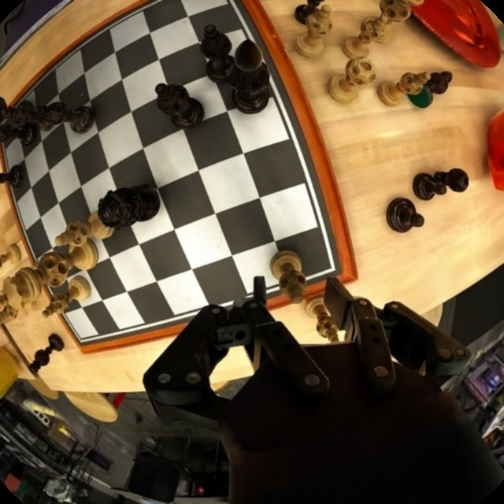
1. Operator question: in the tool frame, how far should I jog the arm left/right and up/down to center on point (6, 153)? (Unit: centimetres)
The gripper should go 34.8cm to the left and 14.5cm up.
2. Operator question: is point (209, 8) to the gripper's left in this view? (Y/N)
Y
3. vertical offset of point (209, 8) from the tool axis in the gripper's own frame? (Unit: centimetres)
The TCP, moving up or down in the tool frame to center on point (209, 8), needs to go 25.2cm up.
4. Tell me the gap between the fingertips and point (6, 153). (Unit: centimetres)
I estimate 38.0cm.
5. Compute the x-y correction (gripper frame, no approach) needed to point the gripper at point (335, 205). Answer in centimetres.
To center point (335, 205) on the tool axis, the gripper moves 4.4cm to the right and 5.3cm up.
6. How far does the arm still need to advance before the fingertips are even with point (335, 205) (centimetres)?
4.9cm along the approach axis.
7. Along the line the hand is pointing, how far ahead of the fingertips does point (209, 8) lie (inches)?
2.0in from the fingertips.
